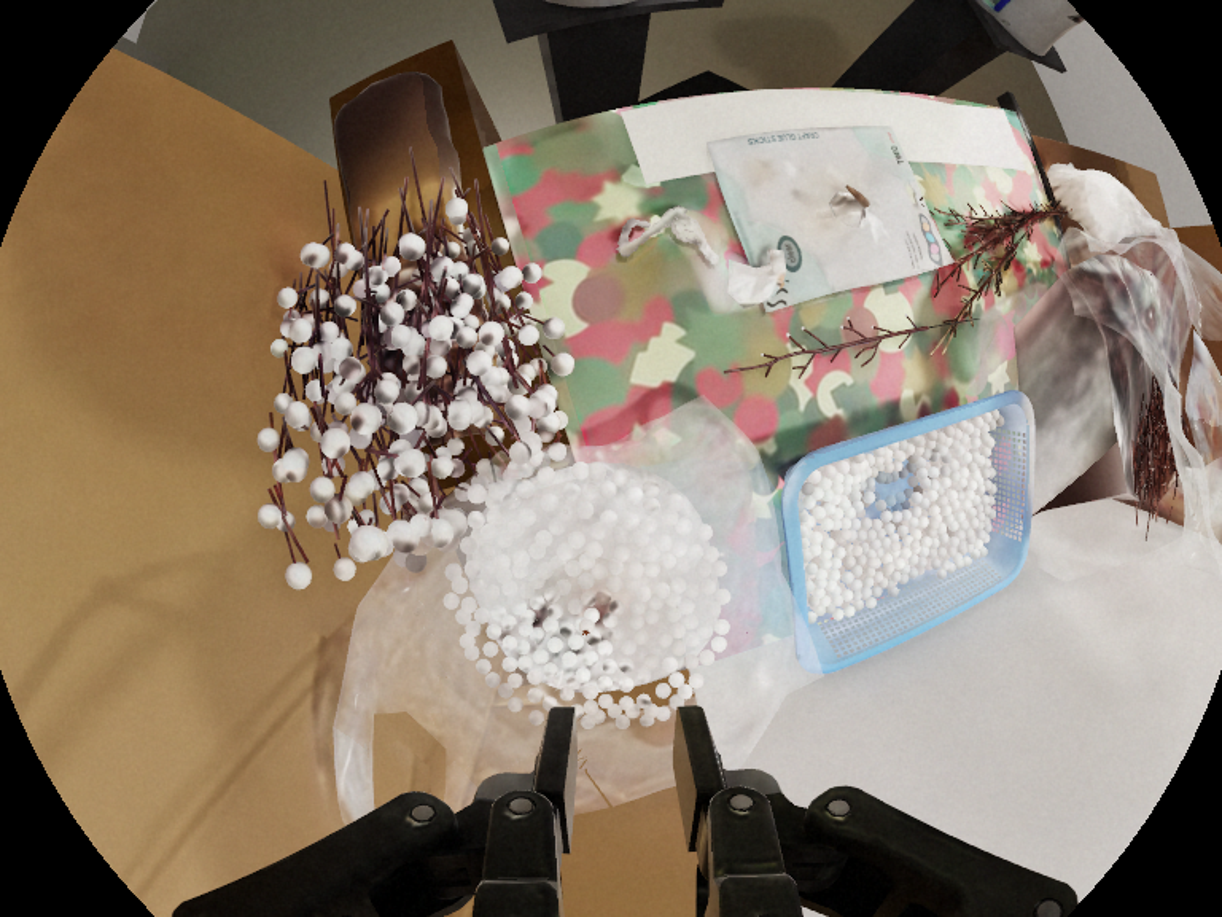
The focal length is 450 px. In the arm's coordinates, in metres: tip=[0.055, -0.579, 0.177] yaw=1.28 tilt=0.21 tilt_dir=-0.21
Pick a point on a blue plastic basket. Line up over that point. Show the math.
Blue plastic basket: at (1017, 406)
Where the gripper would land: (611, 506)
Gap right in the image ≈ 0.359 m
Gap up in the image ≈ 0.083 m
Image right, in the arm's axes = (cos(yaw), sin(yaw)) = (cos(1.28), sin(1.28)) = (0.287, 0.958)
Image up, in the arm's axes = (-sin(yaw), cos(yaw)) = (-0.958, 0.287)
Move = gap right * image right + gap up * image up = 0.359 * (0.287, 0.958) + 0.083 * (-0.958, 0.287) = (0.024, 0.368) m
Target = tip + move = (0.055, -0.579) + (0.024, 0.368) = (0.079, -0.211) m
Distance to move = sqrt(0.024^2 + 0.368^2) = 0.369 m
Already lined up (within 0.02 m)? 0.369 >= 0.02, so no
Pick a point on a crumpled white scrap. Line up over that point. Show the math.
Crumpled white scrap: at (743, 276)
Where the gripper would land: (611, 506)
Gap right in the image ≈ 0.100 m
Gap up in the image ≈ 0.165 m
Image right, in the arm's axes = (cos(yaw), sin(yaw)) = (cos(1.28), sin(1.28)) = (0.287, 0.958)
Image up, in the arm's axes = (-sin(yaw), cos(yaw)) = (-0.958, 0.287)
Move = gap right * image right + gap up * image up = 0.100 * (0.287, 0.958) + 0.165 * (-0.958, 0.287) = (-0.129, 0.143) m
Target = tip + move = (0.055, -0.579) + (-0.129, 0.143) = (-0.074, -0.436) m
Distance to move = sqrt((-0.129)^2 + 0.143^2) = 0.193 m
Already lined up (within 0.02 m)? 0.193 >= 0.02, so no
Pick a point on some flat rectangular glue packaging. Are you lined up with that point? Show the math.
Flat rectangular glue packaging: at (820, 222)
Where the gripper would land: (611, 506)
Gap right in the image ≈ 0.170 m
Gap up in the image ≈ 0.220 m
Image right, in the arm's axes = (cos(yaw), sin(yaw)) = (cos(1.28), sin(1.28)) = (0.287, 0.958)
Image up, in the arm's axes = (-sin(yaw), cos(yaw)) = (-0.958, 0.287)
Move = gap right * image right + gap up * image up = 0.170 * (0.287, 0.958) + 0.220 * (-0.958, 0.287) = (-0.162, 0.226) m
Target = tip + move = (0.055, -0.579) + (-0.162, 0.226) = (-0.107, -0.353) m
Distance to move = sqrt((-0.162)^2 + 0.226^2) = 0.278 m
Lined up (within 0.02 m)? 0.278 >= 0.02, so no
